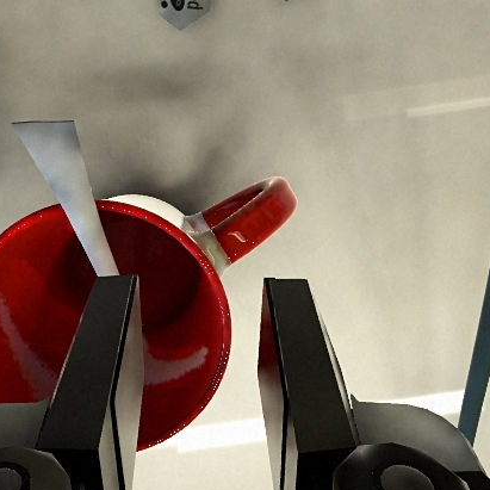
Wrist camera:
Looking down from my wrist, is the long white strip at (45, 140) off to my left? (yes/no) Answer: yes
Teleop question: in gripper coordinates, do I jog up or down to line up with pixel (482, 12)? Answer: up
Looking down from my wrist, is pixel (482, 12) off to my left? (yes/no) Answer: no
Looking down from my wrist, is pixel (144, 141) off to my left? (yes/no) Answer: yes
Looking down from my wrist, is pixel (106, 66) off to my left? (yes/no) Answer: yes
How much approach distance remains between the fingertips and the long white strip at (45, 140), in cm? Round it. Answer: 5 centimeters
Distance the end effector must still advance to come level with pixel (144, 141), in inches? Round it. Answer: 8 inches
